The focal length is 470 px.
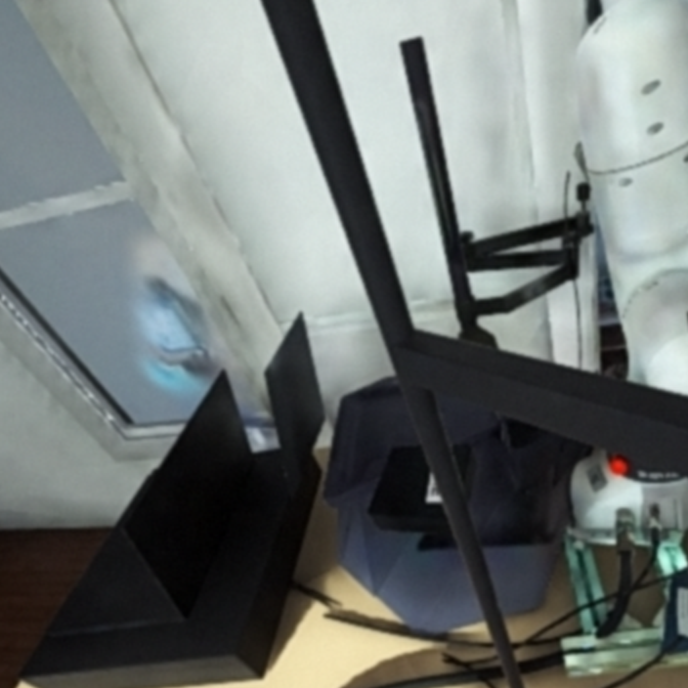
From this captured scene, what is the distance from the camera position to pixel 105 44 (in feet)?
4.06

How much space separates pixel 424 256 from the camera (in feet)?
4.05

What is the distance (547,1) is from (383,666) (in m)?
1.14

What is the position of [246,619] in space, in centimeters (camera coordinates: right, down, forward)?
(-13.6, 41.7, 69.7)

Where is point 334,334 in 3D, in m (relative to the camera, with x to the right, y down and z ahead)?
(0.001, -0.003, 1.459)

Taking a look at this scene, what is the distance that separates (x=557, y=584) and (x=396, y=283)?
2.058ft

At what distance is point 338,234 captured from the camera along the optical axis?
1289mm

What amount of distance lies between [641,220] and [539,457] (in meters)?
0.41

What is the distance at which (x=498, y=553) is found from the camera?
66.6 centimetres

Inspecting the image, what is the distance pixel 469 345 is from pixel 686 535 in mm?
674

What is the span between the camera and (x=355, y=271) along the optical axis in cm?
132.7

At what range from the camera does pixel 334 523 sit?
0.91 metres

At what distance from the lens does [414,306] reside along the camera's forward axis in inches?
51.21

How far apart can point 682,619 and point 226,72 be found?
127.8cm

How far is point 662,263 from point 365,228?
0.43 metres

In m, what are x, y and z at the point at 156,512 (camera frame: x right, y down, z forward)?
(-0.236, 0.239, 0.685)

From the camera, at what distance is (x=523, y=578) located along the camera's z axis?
2.083 ft

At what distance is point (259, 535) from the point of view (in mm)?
838
